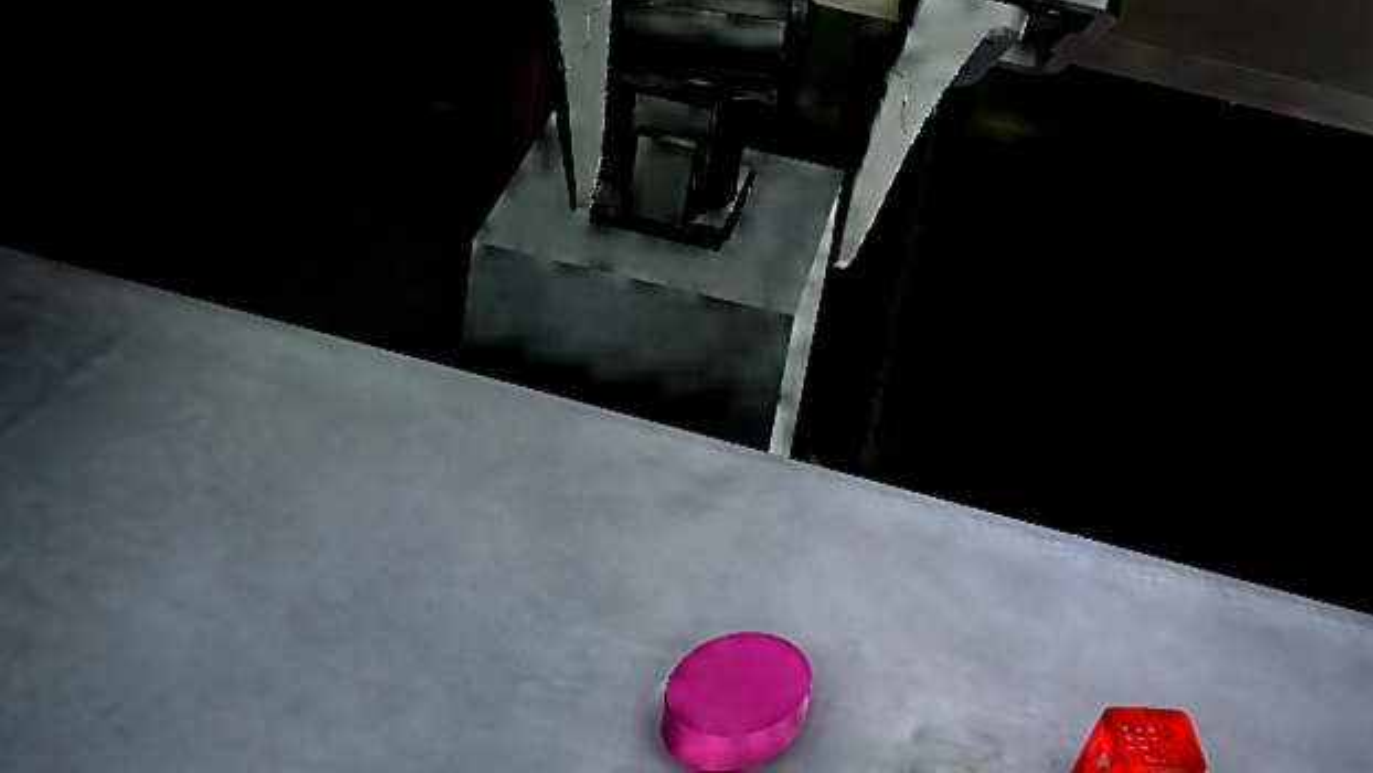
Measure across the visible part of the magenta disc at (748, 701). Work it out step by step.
Real size ≈ 4.6 cm
Edges: (664, 701), (807, 701)
Size in the image = 807 - 664 = 143 px
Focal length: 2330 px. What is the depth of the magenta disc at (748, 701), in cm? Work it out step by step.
Distance from the camera = focal length · real size / size in the image = 2330 · 4.6 / 143 = 75.0 cm
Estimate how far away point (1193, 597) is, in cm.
85.2
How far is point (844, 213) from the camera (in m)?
0.610
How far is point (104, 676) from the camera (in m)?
0.718
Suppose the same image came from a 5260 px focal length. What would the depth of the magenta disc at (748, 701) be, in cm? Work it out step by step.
Distance from the camera = focal length · real size / size in the image = 5260 · 4.6 / 143 = 169.2 cm
